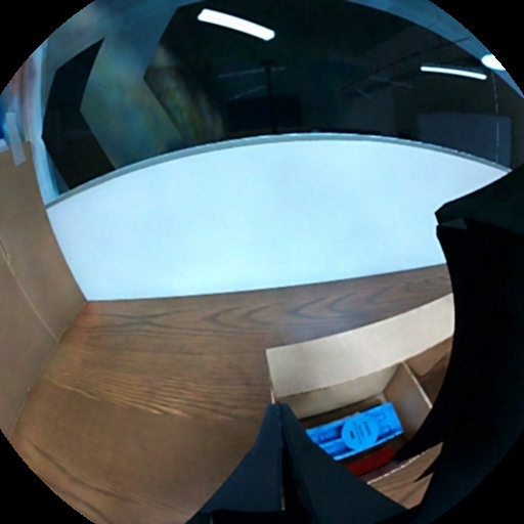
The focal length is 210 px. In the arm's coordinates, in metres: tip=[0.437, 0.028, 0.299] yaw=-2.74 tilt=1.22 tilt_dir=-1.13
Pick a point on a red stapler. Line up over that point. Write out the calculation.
Red stapler: pixel (355, 467)
Where the gripper would land: (284, 461)
Gap right in the image ≈ 0.091 m
Gap up in the image ≈ -0.030 m
Image right, in the arm's axes = (cos(yaw), sin(yaw)) = (cos(-2.74), sin(-2.74)) = (-0.920, -0.391)
Image up, in the arm's axes = (-sin(yaw), cos(yaw)) = (0.391, -0.920)
Move = gap right × image right + gap up × image up = 0.091 × (-0.920, -0.391) + (-0.030) × (0.391, -0.920) = (-0.095, -0.008) m
Goal = tip + move = (0.437, 0.028) + (-0.095, -0.008) = (0.342, 0.020) m
Length of the move = √((-0.095)² + (-0.008)²) = 0.095 m
Lined up before the move (within 0.02 m)? 0.095 ≥ 0.02, so no
